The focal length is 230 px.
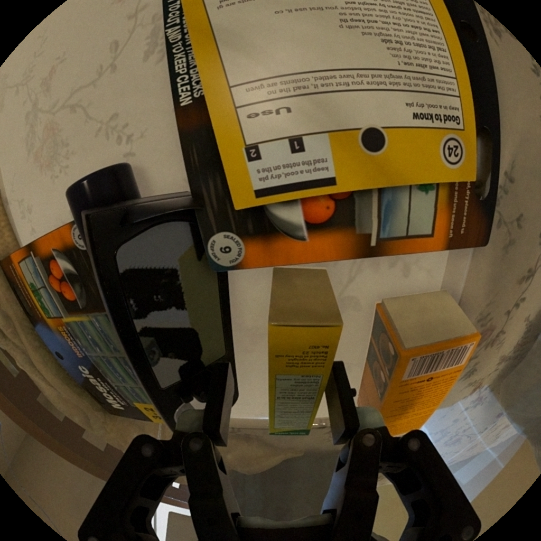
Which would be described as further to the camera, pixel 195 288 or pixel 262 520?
pixel 195 288

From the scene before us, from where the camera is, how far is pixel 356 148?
5.1 cm

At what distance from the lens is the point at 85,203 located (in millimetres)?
68

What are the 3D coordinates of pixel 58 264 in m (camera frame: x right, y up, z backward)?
(-0.126, 0.003, -0.098)

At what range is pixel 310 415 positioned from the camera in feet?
0.354

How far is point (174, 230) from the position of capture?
0.268 ft

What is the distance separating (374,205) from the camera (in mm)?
75

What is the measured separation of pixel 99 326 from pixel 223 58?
155mm

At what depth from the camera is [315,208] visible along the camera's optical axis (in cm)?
7.8

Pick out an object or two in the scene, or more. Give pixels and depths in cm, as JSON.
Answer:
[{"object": "slim yellow green box", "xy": [296, 347], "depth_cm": 8.2}, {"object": "cream cloth", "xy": [58, 368], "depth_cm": 14.3}, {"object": "orange box", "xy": [441, 345], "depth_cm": 8.3}]

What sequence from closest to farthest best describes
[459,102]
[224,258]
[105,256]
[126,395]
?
[459,102]
[105,256]
[224,258]
[126,395]

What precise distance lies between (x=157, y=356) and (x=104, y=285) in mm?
42

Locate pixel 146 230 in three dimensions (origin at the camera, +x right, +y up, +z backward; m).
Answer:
(-0.044, 0.014, -0.073)

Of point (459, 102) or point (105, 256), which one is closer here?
point (459, 102)

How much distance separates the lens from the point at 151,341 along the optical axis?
0.288ft

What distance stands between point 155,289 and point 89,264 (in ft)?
0.183

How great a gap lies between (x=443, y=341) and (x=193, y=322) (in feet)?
0.386

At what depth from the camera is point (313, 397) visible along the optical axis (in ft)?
0.322
